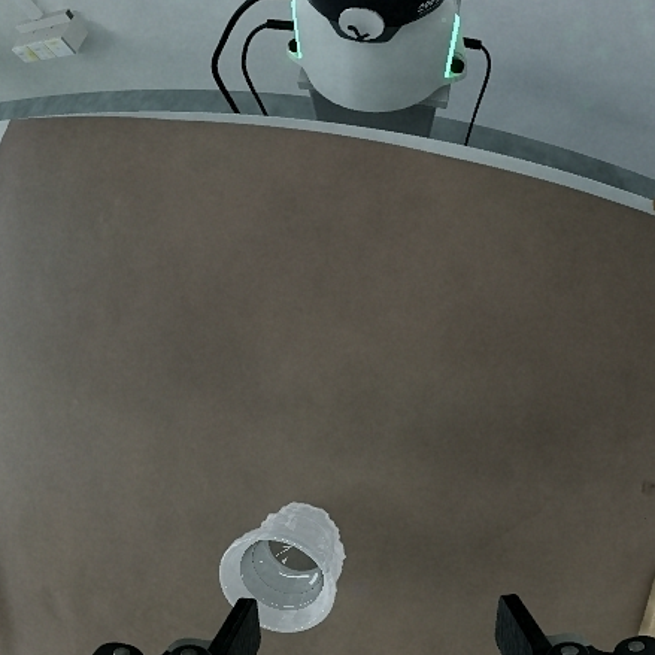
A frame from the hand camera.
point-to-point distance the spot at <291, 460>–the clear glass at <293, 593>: 3.1 inches
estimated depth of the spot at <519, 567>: 8.6 inches
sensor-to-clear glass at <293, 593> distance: 7.5 inches
